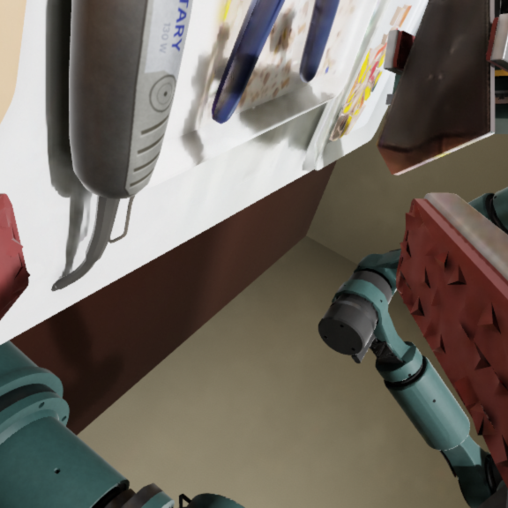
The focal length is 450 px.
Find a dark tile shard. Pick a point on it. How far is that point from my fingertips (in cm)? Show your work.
Where the fingertips would meet: at (213, 241), depth ≈ 7.5 cm
Dark tile shard: at (443, 96), depth ≈ 20.9 cm
Forward = object depth − fingertip depth = 20.9 − 7.5 = 13.4 cm
Right of the fingertips ≈ 9.3 cm
Down from the fingertips ≈ -7.1 cm
Total distance = √(forward² + right² + down²) = √(13.4² + 9.3² + (-7.1)²) = 17.8 cm
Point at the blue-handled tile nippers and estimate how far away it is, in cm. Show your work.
Pixel: (227, 99)
Edge pixels: (231, 52), (255, 63)
Span in the image = √((255 − 231)² + (63 − 52)²) = 26 px
Actual span ≈ 1.7 cm
Depth = focal length × actual span ÷ span in the image = 450 × 1.7 ÷ 26 = 29.4 cm
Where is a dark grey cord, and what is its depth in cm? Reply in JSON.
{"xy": [92, 251], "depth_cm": 25.1}
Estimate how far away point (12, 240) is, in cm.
7.1
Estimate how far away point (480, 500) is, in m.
0.606
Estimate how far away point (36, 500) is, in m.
0.367
